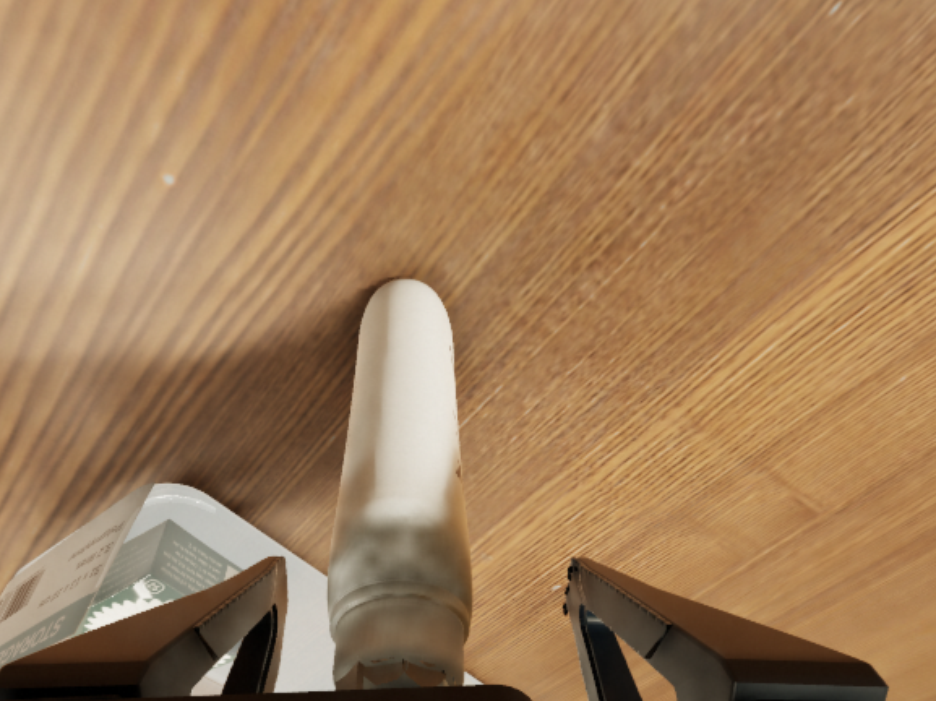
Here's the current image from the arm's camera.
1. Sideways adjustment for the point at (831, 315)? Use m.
Right: 0.128 m
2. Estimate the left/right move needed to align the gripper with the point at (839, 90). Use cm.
Right: 10.4 cm
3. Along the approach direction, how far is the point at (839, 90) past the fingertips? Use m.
Approx. 0.039 m
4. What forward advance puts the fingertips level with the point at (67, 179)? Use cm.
Approx. 4.7 cm
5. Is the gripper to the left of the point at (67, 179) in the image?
No
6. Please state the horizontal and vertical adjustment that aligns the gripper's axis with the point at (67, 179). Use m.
Left: 0.099 m, then up: 0.095 m
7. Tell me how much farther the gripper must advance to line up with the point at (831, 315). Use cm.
Approx. 6.5 cm
